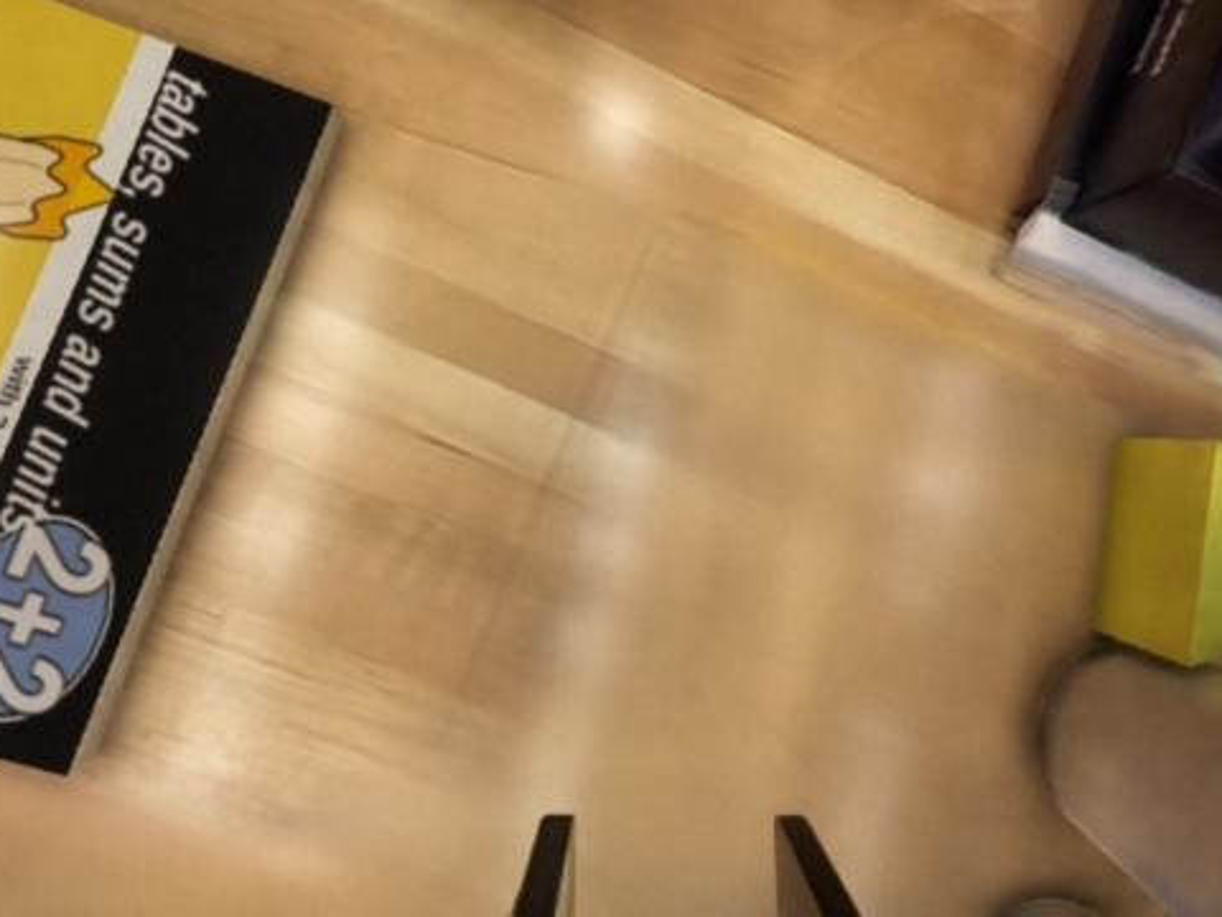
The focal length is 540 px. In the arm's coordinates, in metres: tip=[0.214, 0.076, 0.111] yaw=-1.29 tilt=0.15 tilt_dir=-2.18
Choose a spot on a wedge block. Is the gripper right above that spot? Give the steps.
Wedge block: at (1190, 569)
Going straight down, the gripper lands at: (637, 681)
Error right in the image ≈ 0.180 m
Error up in the image ≈ 0.044 m
Image right, in the arm's axes = (cos(yaw), sin(yaw)) = (cos(-1.29), sin(-1.29)) = (0.277, -0.961)
Image up, in the arm's axes = (-sin(yaw), cos(yaw)) = (0.961, 0.277)
Move = error right × image right + error up × image up = 0.180 × (0.277, -0.961) + 0.044 × (0.961, 0.277) = (0.092, -0.161) m
Goal = tip + move = (0.214, 0.076) + (0.092, -0.161) = (0.306, -0.085) m
Distance to move = √(0.092² + (-0.161)²) = 0.185 m
Lined up (within 0.02 m)? 0.185 ≥ 0.02, so no
